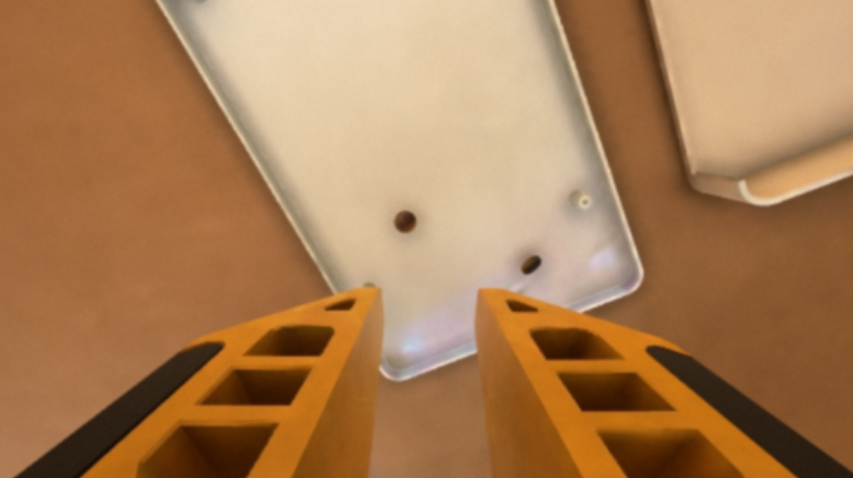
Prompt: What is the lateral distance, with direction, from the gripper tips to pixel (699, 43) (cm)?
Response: The off-center distance of pixel (699, 43) from the gripper centerline is 8.7 centimeters to the right.

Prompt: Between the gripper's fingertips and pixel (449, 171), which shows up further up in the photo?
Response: In the photo, pixel (449, 171) appears further up.

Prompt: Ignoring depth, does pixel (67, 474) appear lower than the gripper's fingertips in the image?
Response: Yes.

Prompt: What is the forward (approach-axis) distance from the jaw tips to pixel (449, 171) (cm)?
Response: The along-axis distance from the fingertips to pixel (449, 171) works out to 6.2 centimeters.

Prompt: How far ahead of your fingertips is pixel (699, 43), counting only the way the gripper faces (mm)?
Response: Pixel (699, 43) lies ahead of the gripper tips, along the gripper axis, by 71 millimeters.

